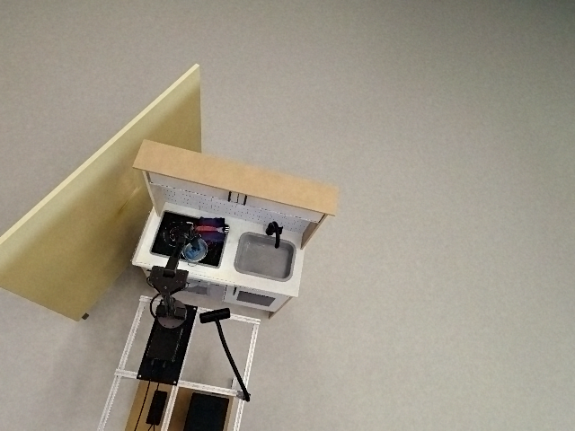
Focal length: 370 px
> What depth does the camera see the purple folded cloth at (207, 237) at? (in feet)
4.9 feet
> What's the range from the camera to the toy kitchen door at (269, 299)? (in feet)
5.3 feet
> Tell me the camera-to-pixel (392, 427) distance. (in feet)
6.5 feet
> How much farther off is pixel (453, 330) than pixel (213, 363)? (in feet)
1.1 feet
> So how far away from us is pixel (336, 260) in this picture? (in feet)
7.6 feet
